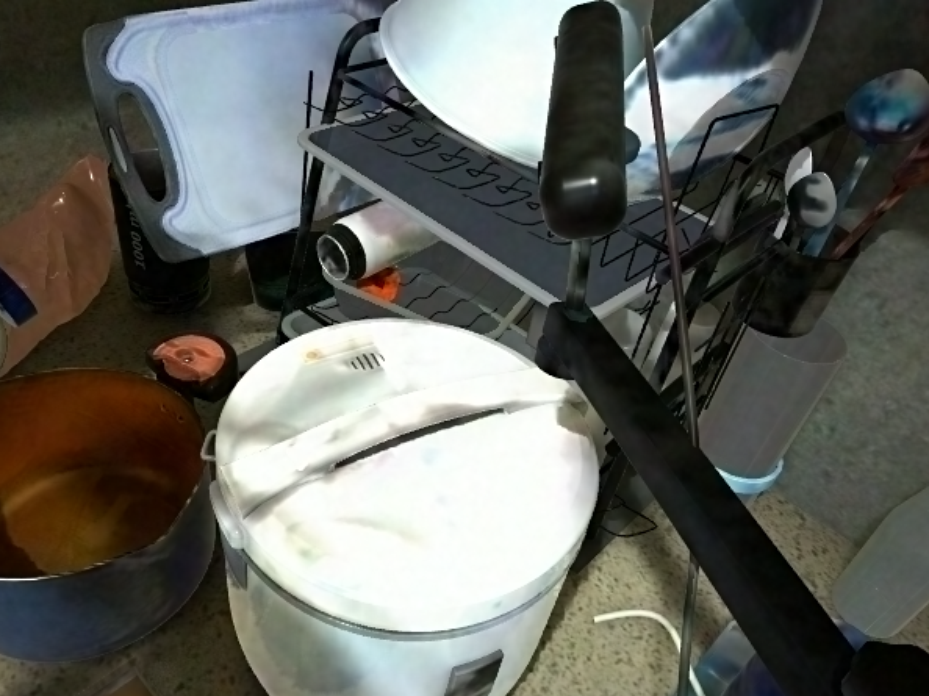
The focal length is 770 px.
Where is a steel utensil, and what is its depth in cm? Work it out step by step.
Location: (815, 205)
Endpoints: (789, 212), (836, 208)
Span in pixels = sqrt((836 - 789)^2 + (212 - 208)^2) = 47 px
True span ≈ 3.6 cm
Distance = focal length * true span / span in pixels = 770 * 3.6 / 47 = 59.0 cm
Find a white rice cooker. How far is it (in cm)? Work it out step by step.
Location: (449, 504)
Endpoints: (202, 450), (553, 605)
Span in pixels = sqrt((553 - 202)^2 + (605 - 450)^2) = 384 px
True span ≈ 25.8 cm
Distance = focal length * true span / span in pixels = 770 * 25.8 / 384 = 51.7 cm
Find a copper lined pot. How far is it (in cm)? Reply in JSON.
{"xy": [96, 513], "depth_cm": 72.5}
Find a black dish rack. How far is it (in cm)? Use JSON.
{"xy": [398, 168], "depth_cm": 77.7}
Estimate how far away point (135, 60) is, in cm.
73.9
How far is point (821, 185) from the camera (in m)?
0.584
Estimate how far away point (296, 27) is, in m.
0.854
